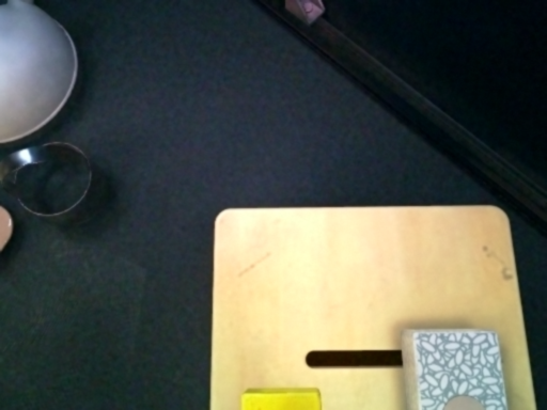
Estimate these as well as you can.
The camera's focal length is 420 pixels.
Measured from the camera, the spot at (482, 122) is 32 cm away.
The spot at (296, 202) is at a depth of 34 cm.
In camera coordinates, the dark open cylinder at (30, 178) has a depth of 33 cm.
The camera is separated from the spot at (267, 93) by 36 cm.
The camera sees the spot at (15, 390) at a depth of 31 cm.
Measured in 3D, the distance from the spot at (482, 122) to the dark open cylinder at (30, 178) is 35 cm.
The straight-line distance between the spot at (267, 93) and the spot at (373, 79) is 9 cm.
